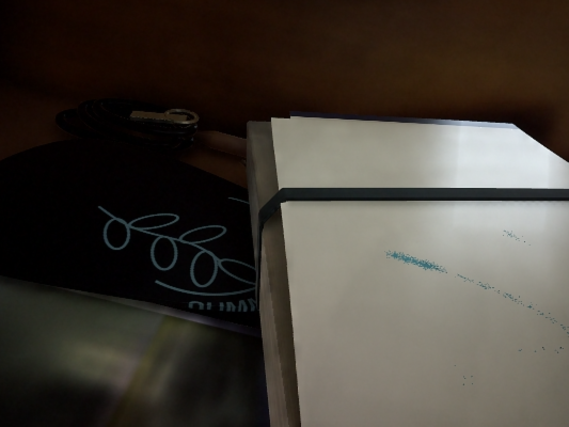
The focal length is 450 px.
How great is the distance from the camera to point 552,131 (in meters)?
0.15

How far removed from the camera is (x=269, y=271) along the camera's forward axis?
0.218 feet

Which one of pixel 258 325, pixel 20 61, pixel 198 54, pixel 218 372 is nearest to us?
pixel 218 372

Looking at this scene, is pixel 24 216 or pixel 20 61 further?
pixel 20 61

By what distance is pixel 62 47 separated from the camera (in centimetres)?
19.0

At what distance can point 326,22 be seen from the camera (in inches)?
6.17

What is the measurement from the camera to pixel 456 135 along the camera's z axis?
4.80 inches

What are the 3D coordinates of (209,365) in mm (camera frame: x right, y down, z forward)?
(-15, 30, 87)

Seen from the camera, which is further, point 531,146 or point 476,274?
point 531,146

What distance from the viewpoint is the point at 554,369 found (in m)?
0.04

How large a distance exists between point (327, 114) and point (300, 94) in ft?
0.13

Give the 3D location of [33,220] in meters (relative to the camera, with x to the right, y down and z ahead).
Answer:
(-0.063, 0.002, 0.111)

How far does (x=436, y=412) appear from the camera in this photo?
1.55 inches

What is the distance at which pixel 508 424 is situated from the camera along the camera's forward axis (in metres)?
0.04

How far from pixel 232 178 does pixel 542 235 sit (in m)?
0.11

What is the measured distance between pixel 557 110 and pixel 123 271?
0.14m

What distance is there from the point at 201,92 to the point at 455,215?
0.13 metres

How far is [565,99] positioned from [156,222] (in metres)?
0.14

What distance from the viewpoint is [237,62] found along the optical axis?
0.17 m

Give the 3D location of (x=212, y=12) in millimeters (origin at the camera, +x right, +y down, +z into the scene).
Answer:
(-27, -75, 166)

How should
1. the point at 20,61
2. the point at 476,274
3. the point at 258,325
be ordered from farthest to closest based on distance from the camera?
1. the point at 20,61
2. the point at 258,325
3. the point at 476,274

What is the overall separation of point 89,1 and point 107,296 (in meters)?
0.14

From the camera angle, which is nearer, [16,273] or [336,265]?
[336,265]
